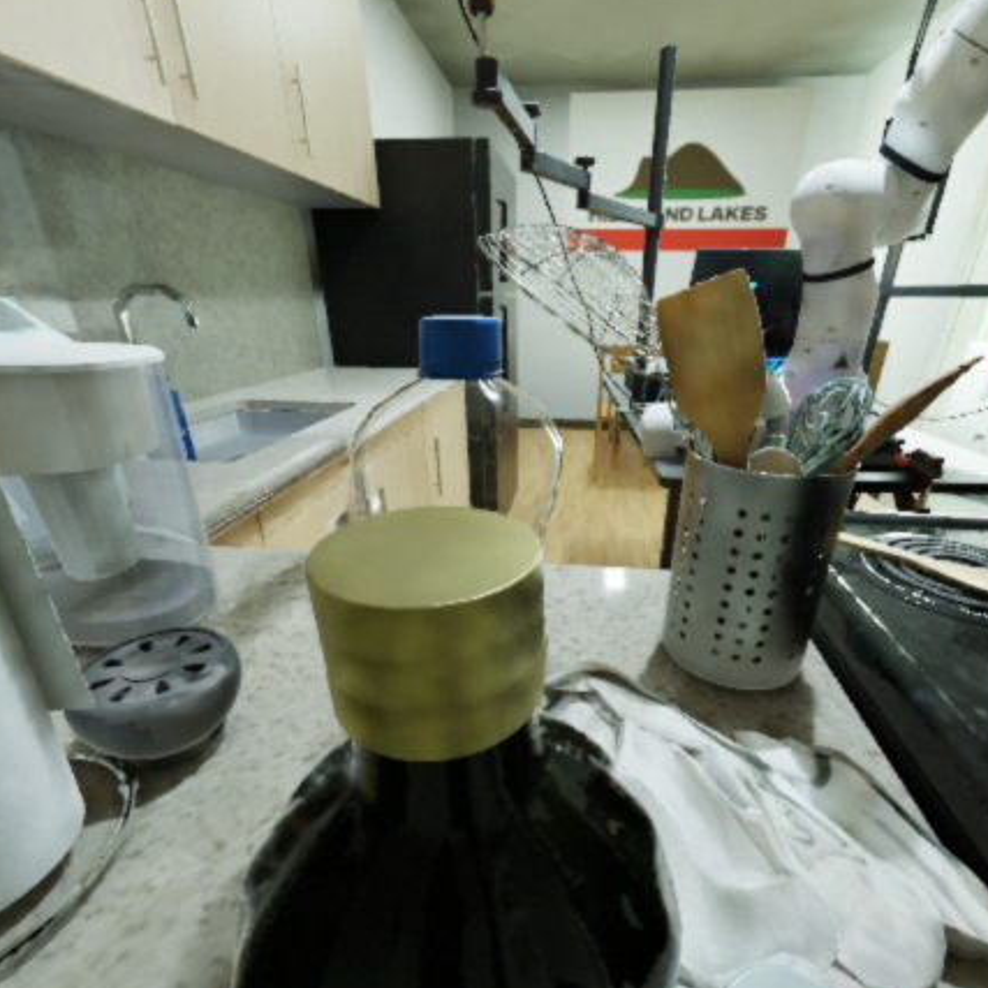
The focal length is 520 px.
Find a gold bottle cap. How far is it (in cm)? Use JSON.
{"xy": [454, 600], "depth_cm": 5.9}
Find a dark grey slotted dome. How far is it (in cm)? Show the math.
Location: (149, 688)
Opposite edges: (88, 661), (226, 719)
Span in the image = sqrt((226 - 88)^2 + (719 - 661)^2) = 150 px
Real span: about 9.7 cm
Depth = focal length * real span / span in the image = 520 * 9.7 / 150 = 33.6 cm
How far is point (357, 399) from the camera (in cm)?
155.5
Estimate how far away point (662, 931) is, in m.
0.09
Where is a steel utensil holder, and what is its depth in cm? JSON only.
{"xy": [806, 494], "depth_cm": 34.0}
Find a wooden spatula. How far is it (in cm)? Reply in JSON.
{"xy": [727, 408], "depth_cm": 35.1}
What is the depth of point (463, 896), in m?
0.07
